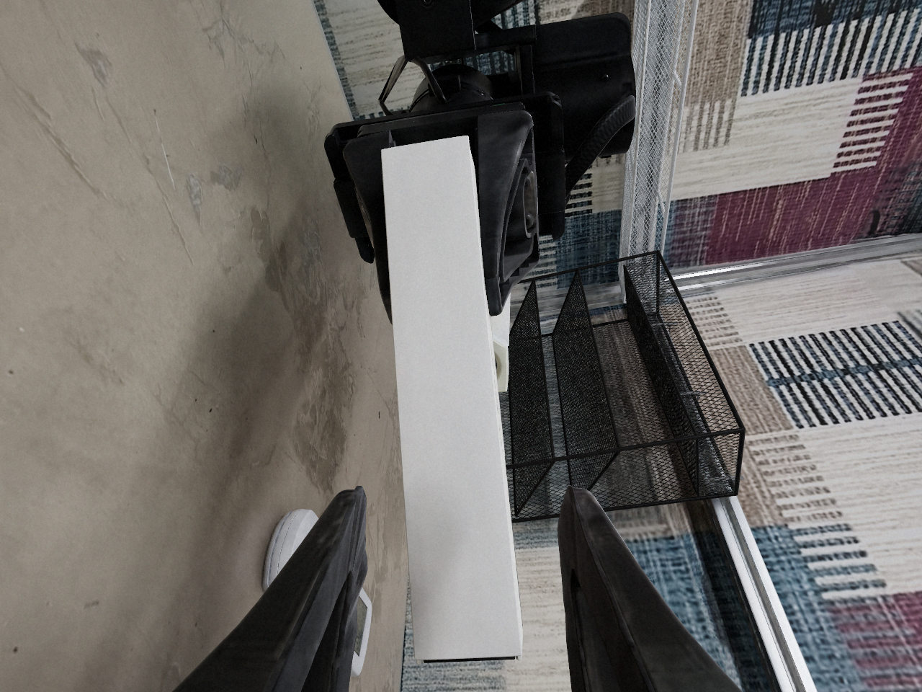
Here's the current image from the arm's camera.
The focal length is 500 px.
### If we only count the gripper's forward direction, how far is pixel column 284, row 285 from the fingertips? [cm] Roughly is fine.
26 centimetres

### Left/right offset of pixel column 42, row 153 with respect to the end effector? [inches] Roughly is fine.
left by 6 inches

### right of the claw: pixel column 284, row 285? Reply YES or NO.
NO

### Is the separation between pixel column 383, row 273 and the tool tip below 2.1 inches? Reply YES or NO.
NO

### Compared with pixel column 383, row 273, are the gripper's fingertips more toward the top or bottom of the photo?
bottom

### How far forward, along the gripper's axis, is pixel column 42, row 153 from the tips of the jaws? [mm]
131 millimetres

